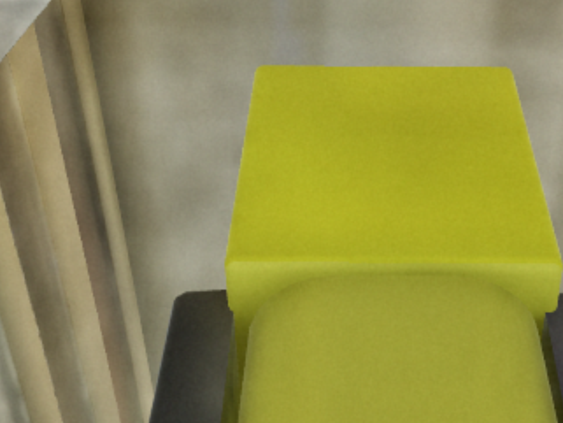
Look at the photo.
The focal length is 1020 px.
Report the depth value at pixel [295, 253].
I'd say 93 millimeters.

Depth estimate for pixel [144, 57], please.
About 168 millimeters from the camera.

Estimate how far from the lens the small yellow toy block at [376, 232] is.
I'd estimate 95 millimeters.

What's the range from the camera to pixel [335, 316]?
I'd estimate 88 millimeters.

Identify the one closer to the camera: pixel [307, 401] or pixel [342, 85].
Pixel [307, 401], I think.

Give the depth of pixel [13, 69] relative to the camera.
Close to 132 millimeters.

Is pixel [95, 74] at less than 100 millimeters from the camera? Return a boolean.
False

